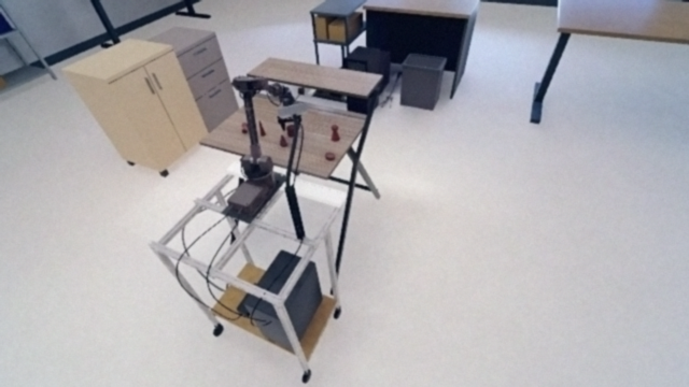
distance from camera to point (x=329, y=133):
1.4 m
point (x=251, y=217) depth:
1.1 m
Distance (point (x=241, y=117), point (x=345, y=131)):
0.5 m
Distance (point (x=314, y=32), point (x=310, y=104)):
1.5 m
